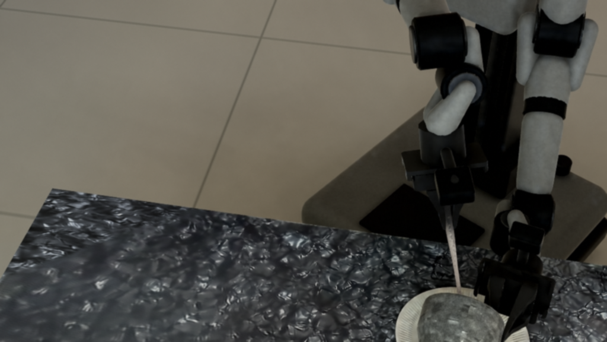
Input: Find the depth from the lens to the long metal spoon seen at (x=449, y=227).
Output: 3.9 feet.
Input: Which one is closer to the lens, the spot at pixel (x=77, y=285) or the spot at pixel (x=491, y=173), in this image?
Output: The spot at pixel (x=77, y=285).
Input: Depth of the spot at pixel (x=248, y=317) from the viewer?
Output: 4.3 feet.
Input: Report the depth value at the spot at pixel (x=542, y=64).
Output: 4.5 feet.
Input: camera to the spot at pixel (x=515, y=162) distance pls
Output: 5.9 feet.
